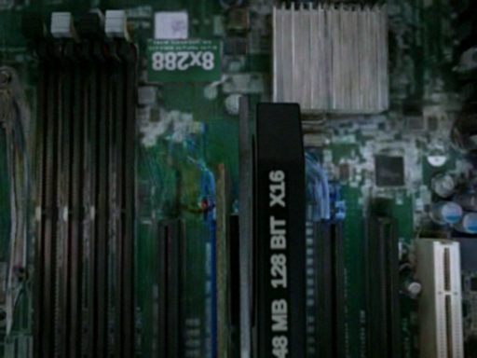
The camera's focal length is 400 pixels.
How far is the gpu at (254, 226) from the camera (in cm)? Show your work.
Real size ~ 1.5 cm
Edge pixels: (216, 227), (305, 226)
Size in the image = sqrt((305 - 216)**2 + (227 - 226)**2) = 89 px
Distance from the camera = focal length * real size / size in the image = 400 * 1.5 / 89 = 6.7 cm
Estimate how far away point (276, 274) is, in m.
0.07
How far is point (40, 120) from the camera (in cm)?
15.3
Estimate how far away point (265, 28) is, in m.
0.16
